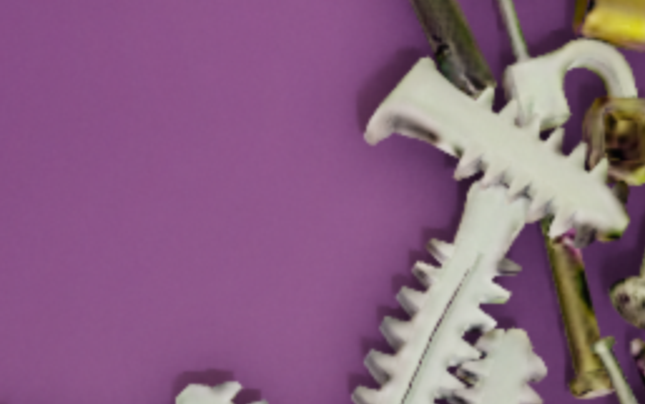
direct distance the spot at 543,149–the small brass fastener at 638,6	2.0 cm
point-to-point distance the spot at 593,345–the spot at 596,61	3.4 cm
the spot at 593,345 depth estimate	70.8 cm
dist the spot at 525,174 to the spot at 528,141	0.4 cm
